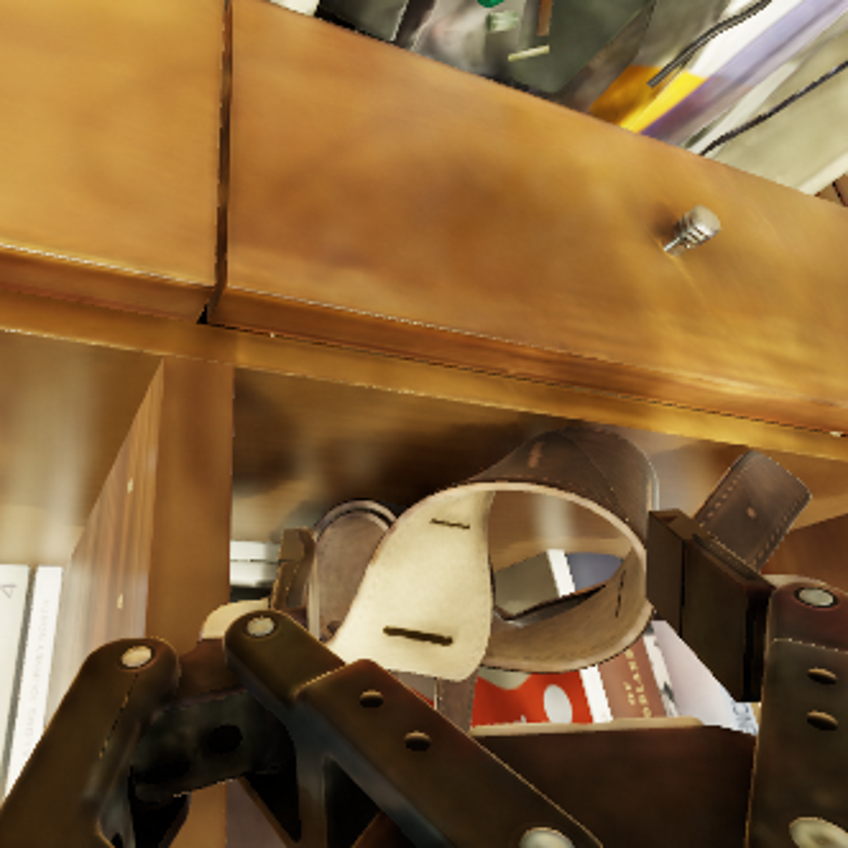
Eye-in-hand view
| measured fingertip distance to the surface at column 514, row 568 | 27.2 centimeters |
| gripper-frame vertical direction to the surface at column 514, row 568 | down |
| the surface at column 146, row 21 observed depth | 21.9 centimeters |
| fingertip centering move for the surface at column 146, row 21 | 8.9 centimeters left, then 13.3 centimeters up |
